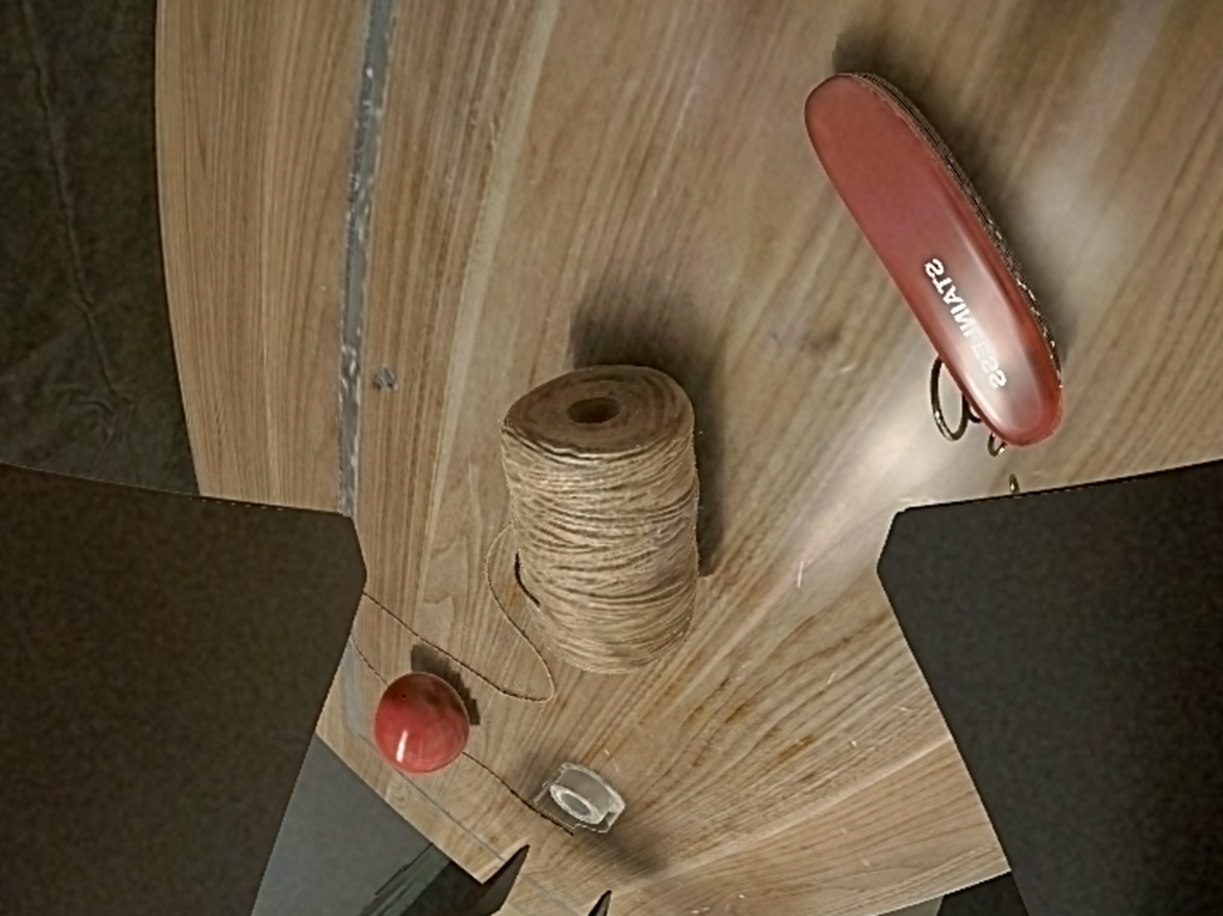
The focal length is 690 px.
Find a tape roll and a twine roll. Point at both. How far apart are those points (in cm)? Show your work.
Tape roll: pixel (589, 800), depth ~ 41.3 cm
Twine roll: pixel (628, 556), depth ~ 22.3 cm
Gap in the image plane ~ 23.7 cm
Depth gap = 41.3 - 22.3 = 19.0 cm
Total distance = sqrt(gap in the image plane**2 + depth gap**2) = sqrt(23.7**2 + 19.0**2) = 30.4 cm
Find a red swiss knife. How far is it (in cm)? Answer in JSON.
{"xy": [973, 328], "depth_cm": 15.4}
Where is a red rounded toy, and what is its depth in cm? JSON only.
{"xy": [427, 729], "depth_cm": 44.9}
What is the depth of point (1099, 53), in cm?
12.9
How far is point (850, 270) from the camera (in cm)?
19.8
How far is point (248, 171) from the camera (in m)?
0.372
